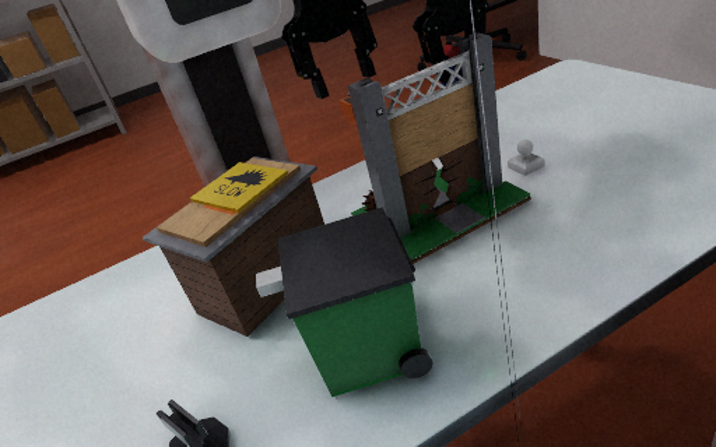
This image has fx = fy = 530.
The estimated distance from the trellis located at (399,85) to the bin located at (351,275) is 9.3in.
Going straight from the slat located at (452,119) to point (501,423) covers 34.8in.
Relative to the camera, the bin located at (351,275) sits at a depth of 17.1in.
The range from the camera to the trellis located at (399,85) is 22.2in.
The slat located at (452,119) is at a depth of 24.3in.
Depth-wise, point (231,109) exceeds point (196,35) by 9.7in.
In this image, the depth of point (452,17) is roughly 23.1in.
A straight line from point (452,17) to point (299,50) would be 7.2in long.
